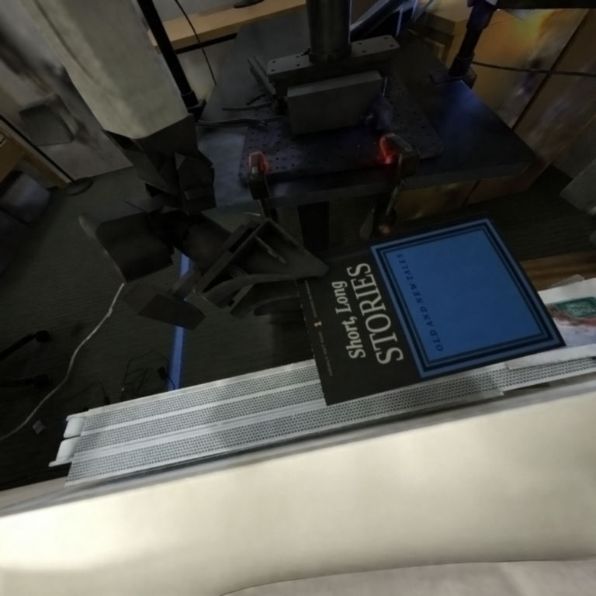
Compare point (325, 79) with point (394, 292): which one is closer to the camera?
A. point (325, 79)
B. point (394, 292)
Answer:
B
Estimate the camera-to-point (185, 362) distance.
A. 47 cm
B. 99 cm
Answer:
B
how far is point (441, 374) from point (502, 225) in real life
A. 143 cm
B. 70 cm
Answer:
A
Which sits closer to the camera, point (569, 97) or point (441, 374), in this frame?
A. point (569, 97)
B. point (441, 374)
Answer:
B
